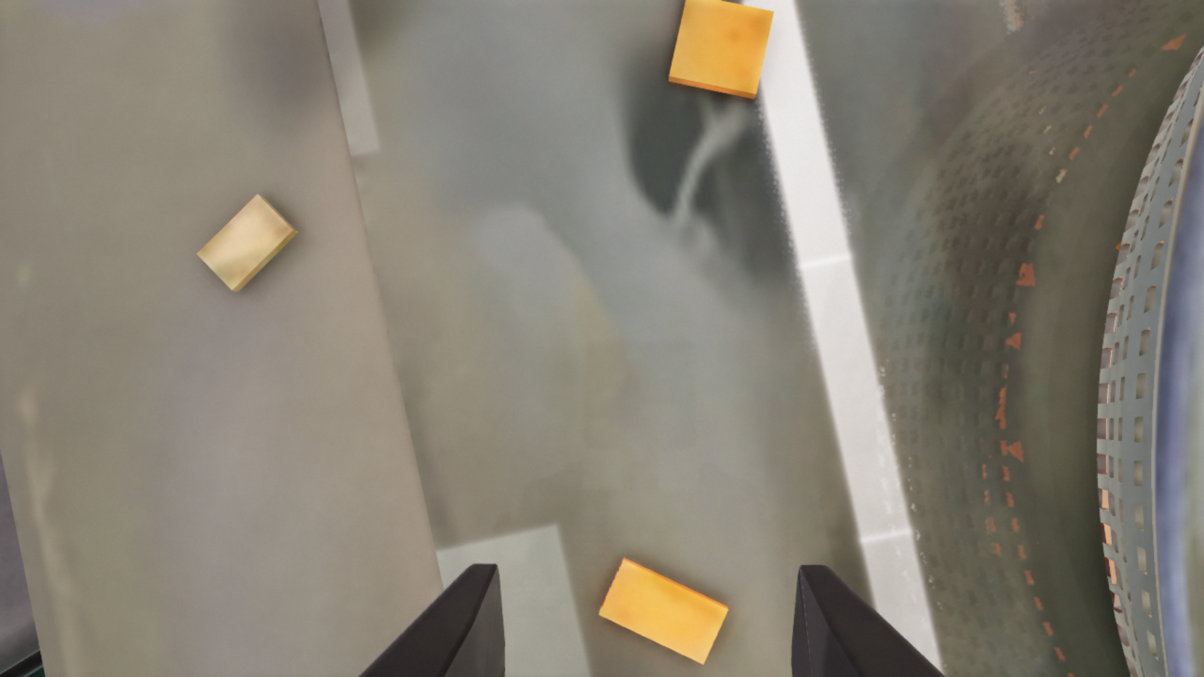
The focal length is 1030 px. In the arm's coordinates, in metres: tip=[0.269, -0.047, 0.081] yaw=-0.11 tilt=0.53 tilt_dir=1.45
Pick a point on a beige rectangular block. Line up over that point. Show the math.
Beige rectangular block: pixel (233, 253)
Going straight down, the gripper lands at: (643, 521)
Offset right in the image ~ -0.078 m
Offset up in the image ~ 0.051 m
Image right, in the arm's axes = (cos(yaw), sin(yaw)) = (cos(-0.11), sin(-0.11)) = (0.994, -0.110)
Image up, in the arm's axes = (-sin(yaw), cos(yaw)) = (0.110, 0.994)
Move = offset right * image right + offset up * image up = -0.078 * (0.994, -0.110) + 0.051 * (0.110, 0.994) = (-0.072, 0.059) m
Target = tip + move = (0.269, -0.047) + (-0.072, 0.059) = (0.197, 0.012) m
Length of the move = sqrt((-0.072)**2 + 0.059**2) = 0.093 m
Already lined up (within 0.02 m)? 0.093 >= 0.02, so no
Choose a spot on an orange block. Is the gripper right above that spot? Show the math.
Orange block: pixel (711, 28)
Going straight down, the gripper lands at: (643, 521)
Offset right in the image ~ 0.013 m
Offset up in the image ~ 0.091 m
Image right, in the arm's axes = (cos(yaw), sin(yaw)) = (cos(-0.11), sin(-0.11)) = (0.994, -0.110)
Image up, in the arm's axes = (-sin(yaw), cos(yaw)) = (0.110, 0.994)
Move = offset right * image right + offset up * image up = 0.013 * (0.994, -0.110) + 0.091 * (0.110, 0.994) = (0.023, 0.089) m
Target = tip + move = (0.269, -0.047) + (0.023, 0.089) = (0.292, 0.042) m
Length of the move = sqrt(0.023**2 + 0.089**2) = 0.092 m
Lined up (within 0.02 m)? 0.092 >= 0.02, so no
